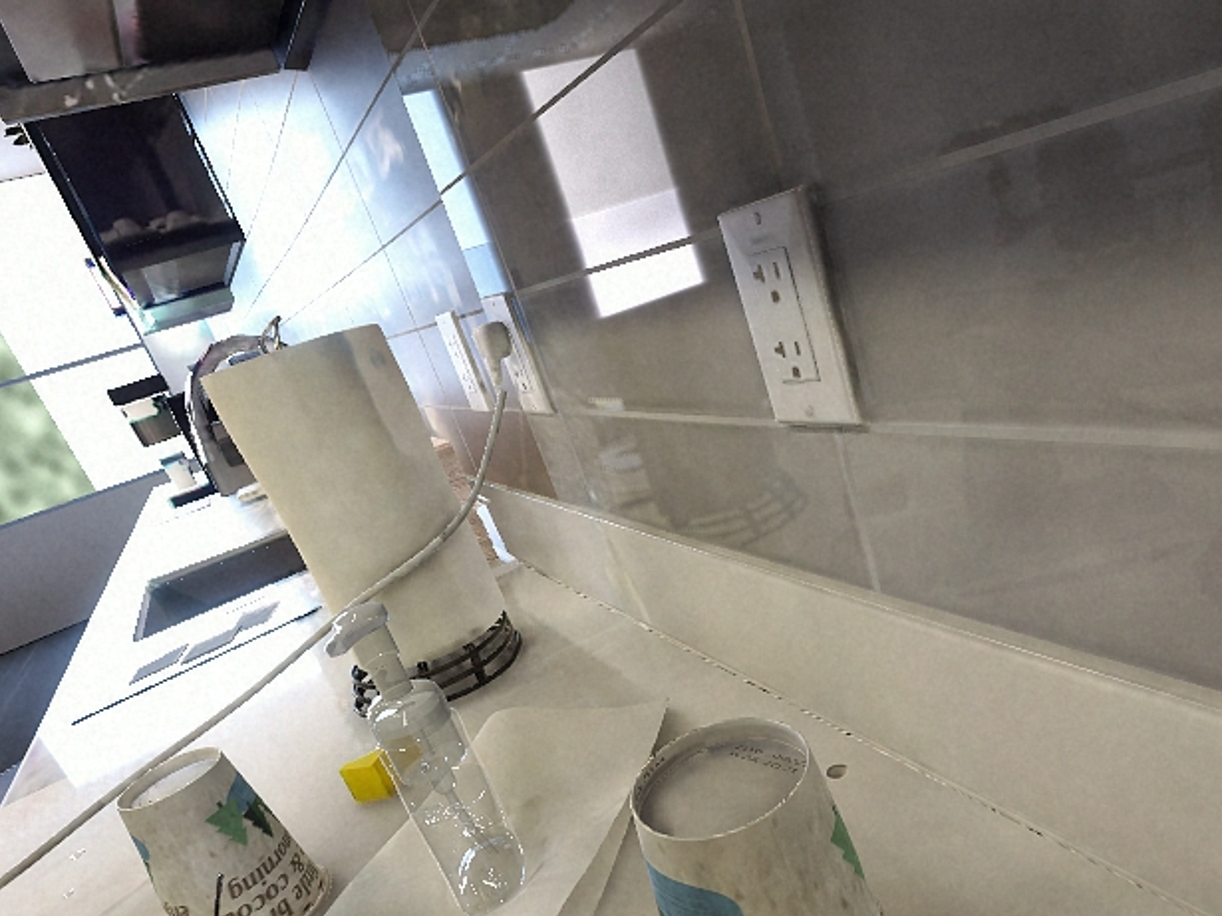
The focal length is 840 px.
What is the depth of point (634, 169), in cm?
49.2
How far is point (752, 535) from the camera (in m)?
0.572
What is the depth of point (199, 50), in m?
0.894
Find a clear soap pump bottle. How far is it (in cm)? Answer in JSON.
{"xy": [452, 767], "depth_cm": 46.8}
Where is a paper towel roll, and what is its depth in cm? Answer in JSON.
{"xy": [384, 469], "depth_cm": 71.2}
